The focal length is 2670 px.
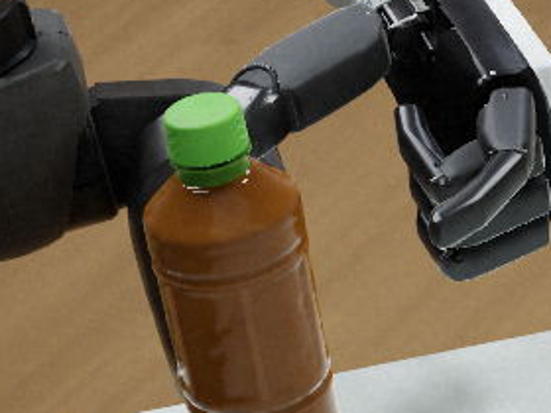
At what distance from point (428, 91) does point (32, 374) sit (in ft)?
5.223

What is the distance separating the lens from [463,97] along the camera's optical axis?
3.685ft

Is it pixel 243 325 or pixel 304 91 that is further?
pixel 304 91

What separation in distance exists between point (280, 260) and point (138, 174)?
1.653 feet

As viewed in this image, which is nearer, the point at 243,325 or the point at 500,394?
the point at 243,325

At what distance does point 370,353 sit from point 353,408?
1446 millimetres

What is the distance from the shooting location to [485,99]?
1.111 m

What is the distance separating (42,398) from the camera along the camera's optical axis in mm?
2677

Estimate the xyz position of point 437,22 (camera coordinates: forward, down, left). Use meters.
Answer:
(1.166, -0.080, -0.071)

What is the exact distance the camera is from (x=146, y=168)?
59.17 inches

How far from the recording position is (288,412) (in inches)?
40.94

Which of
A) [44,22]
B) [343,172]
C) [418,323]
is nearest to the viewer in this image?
[44,22]

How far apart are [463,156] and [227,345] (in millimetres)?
151

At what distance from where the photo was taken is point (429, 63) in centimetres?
115.5

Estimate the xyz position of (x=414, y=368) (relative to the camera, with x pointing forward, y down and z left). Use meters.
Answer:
(1.220, 0.074, -0.063)

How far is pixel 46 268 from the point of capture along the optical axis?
2.911 m

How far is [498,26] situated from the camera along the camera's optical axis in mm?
1138
